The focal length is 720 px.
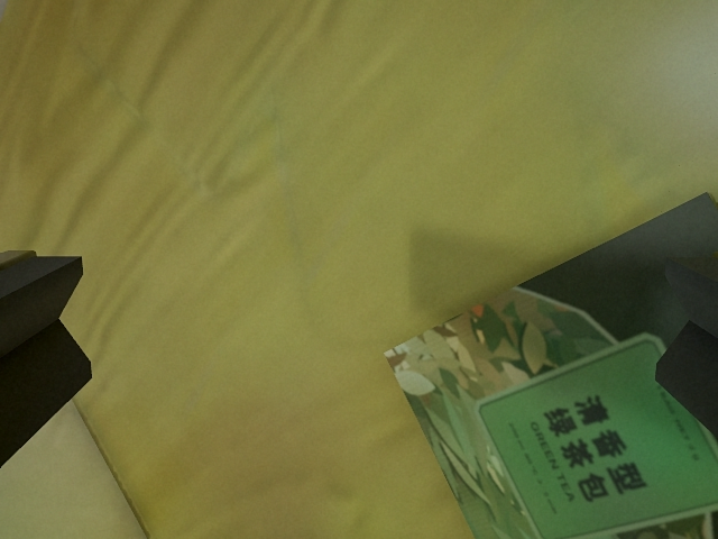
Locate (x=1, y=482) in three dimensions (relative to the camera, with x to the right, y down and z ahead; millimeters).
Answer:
(-129, 77, 259)

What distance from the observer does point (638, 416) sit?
0.15 metres

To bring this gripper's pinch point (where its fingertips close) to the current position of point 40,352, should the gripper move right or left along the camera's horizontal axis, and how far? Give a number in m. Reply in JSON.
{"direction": "left", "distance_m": 0.049}

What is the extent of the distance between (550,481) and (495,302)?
0.04m

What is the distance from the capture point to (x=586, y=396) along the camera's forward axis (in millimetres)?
156

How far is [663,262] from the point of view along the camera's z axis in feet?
0.47

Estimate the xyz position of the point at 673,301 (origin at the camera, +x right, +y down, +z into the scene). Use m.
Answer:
(0.063, 0.006, 0.144)

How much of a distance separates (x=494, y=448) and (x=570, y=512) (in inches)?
0.87

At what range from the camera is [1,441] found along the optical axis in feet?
0.29

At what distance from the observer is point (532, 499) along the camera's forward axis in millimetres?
169

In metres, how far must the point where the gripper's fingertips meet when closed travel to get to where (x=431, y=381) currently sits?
0.06

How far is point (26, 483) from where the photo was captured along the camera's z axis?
0.868 ft

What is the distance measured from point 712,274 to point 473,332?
0.08 metres

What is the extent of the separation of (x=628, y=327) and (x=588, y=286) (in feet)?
0.04

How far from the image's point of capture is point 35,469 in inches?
10.61

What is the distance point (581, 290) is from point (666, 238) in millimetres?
21

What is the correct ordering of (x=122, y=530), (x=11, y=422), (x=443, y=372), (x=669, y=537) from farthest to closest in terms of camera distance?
(x=122, y=530)
(x=443, y=372)
(x=669, y=537)
(x=11, y=422)

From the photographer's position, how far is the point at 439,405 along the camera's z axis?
0.596ft

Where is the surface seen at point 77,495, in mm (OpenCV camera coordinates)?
(-107, 86, 274)

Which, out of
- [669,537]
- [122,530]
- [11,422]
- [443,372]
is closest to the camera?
[11,422]

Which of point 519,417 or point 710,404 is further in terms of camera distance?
point 519,417

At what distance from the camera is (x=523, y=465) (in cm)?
16.9

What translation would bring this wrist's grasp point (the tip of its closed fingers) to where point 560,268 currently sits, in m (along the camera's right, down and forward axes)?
(0.042, -0.004, 0.026)

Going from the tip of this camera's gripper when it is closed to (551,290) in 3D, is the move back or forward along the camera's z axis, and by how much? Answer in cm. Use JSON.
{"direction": "forward", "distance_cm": 2.8}

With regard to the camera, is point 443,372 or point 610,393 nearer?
point 610,393

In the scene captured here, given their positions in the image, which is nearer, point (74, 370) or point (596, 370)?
point (74, 370)

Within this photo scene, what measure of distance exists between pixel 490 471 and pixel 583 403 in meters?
0.03
